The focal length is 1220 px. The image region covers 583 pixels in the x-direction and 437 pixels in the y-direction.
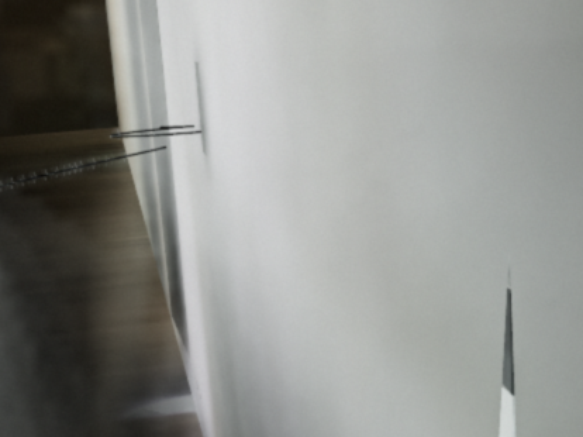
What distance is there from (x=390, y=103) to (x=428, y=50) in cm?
7.0

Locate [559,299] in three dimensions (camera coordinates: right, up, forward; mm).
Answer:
(77, -23, 345)

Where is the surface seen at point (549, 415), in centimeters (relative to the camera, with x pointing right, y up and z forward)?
(7.8, -5.9, 36.3)

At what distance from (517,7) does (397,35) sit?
0.146 meters

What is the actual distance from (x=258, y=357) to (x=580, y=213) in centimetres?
84.2

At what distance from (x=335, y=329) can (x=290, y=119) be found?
160mm

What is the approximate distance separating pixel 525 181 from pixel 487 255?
5.1 cm

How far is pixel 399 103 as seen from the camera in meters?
0.510

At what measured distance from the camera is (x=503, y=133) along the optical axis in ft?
1.250

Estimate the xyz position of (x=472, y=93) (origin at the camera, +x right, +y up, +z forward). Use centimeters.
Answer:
(6.1, 4.2, 40.9)

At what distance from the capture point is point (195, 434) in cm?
220.2

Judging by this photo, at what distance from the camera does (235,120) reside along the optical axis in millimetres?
1128

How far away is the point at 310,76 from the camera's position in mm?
715

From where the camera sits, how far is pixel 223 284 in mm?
1445

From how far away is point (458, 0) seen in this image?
1.361 feet

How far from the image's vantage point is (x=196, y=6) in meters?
1.409

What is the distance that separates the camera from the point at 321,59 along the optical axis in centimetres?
67.4
